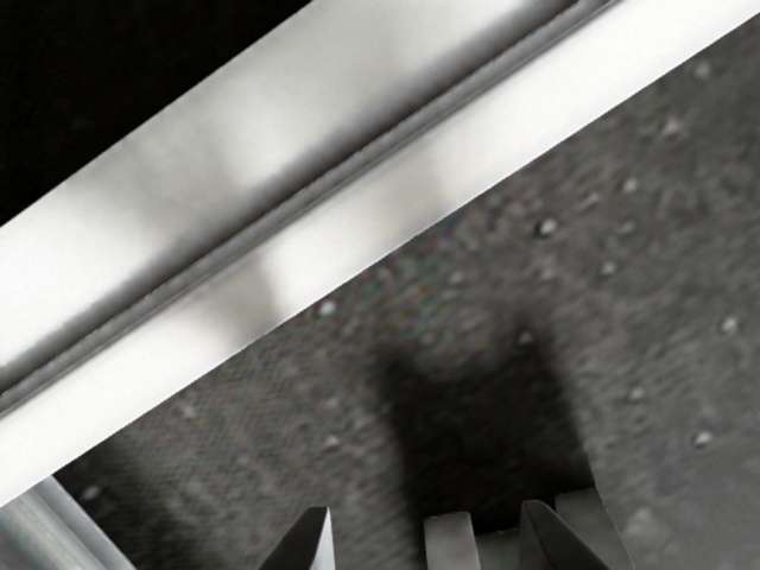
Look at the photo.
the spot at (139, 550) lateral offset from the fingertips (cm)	left 7.5
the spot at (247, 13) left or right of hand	left
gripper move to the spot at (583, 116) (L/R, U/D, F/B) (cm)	right 2.3; up 5.2; forward 3.2
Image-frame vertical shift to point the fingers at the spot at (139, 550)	down
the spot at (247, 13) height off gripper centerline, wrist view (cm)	up 5.7
